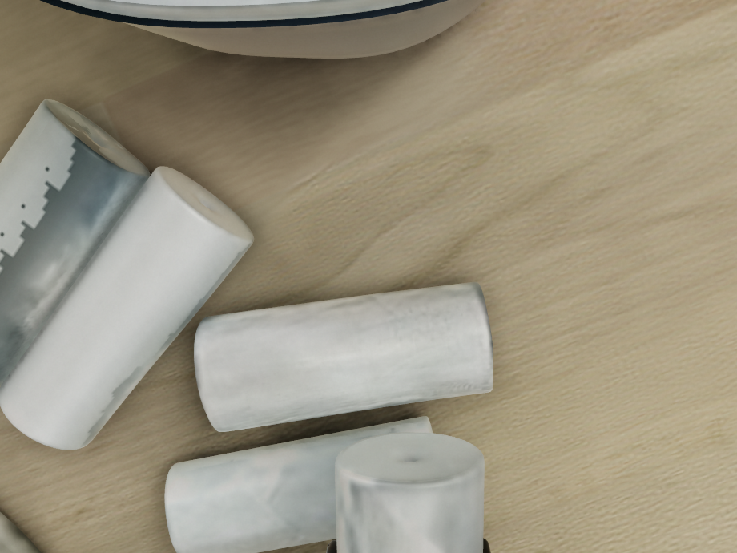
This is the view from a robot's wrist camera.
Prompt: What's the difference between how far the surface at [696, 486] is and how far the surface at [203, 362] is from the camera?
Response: 3.8 centimeters

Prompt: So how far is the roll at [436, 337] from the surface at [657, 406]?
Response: 8.4 centimeters

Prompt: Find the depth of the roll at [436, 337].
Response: 19.8 centimeters

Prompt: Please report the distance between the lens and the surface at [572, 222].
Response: 22.0 centimeters

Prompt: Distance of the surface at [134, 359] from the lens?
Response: 20.3 centimeters

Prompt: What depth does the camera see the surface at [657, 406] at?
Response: 23.2 centimeters

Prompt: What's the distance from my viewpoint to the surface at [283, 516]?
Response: 20.9 centimeters

